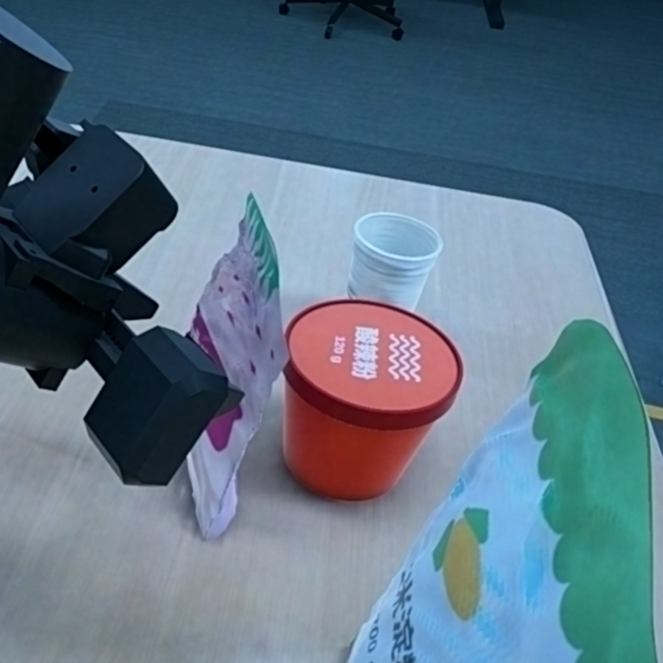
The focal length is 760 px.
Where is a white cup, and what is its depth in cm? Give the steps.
Pixel: (406, 254)
Opposite edges: (352, 252), (431, 268)
Apparent size = sqrt((431 - 352)**2 + (268 - 252)**2) = 81 px
Actual size ~ 6.4 cm
Depth = focal length * actual size / apparent size = 760 * 6.4 / 81 = 60.0 cm
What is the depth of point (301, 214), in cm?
83.1
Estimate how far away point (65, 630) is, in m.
0.443
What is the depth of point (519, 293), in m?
0.758
